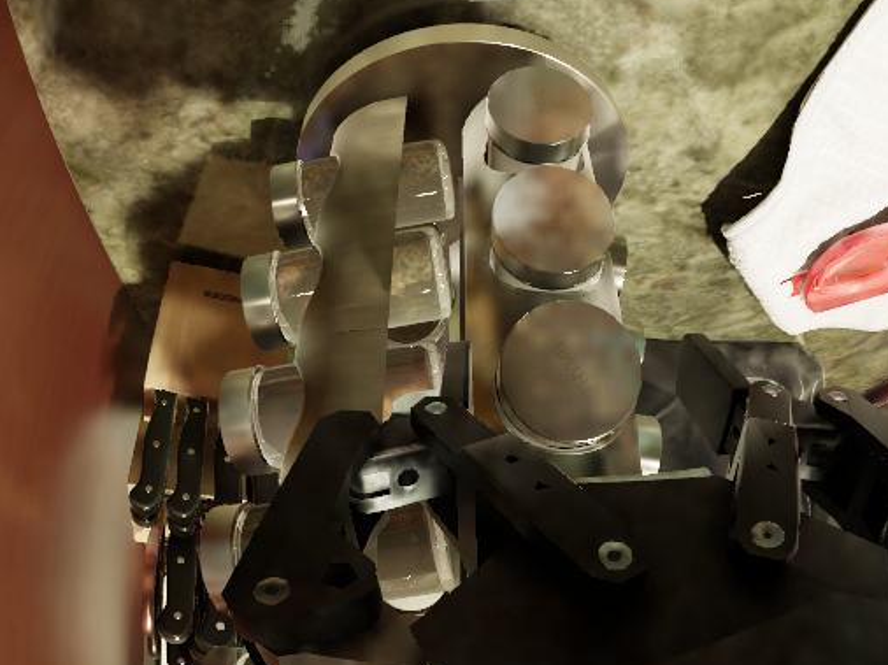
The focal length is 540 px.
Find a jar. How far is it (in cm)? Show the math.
Pixel: (278, 388)
Edges: (277, 366), (277, 468)
Span in pixels = 468 - 366 = 102 px
True span ≈ 3.9 cm
Depth = focal length × true span / span in pixels = 540 × 3.9 / 102 = 20.6 cm
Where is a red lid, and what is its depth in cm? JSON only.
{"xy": [866, 260], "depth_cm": 38.7}
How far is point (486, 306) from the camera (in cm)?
19.7
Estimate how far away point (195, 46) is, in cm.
23.6
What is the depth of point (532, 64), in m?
0.230
